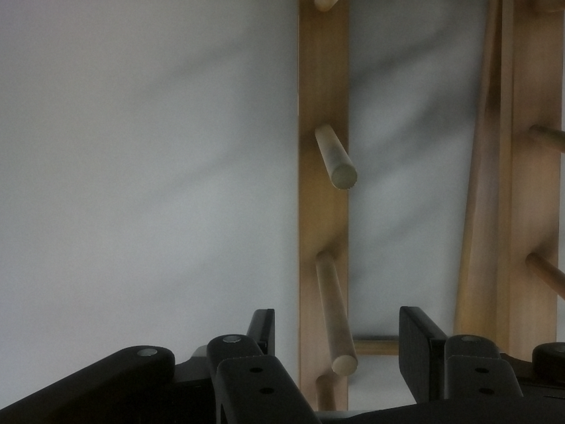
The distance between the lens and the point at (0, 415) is 8 cm.
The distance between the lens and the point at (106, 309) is 31 cm.
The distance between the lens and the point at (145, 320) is 31 cm.
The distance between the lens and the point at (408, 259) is 29 cm.
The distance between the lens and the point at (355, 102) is 27 cm.
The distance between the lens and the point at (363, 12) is 25 cm.
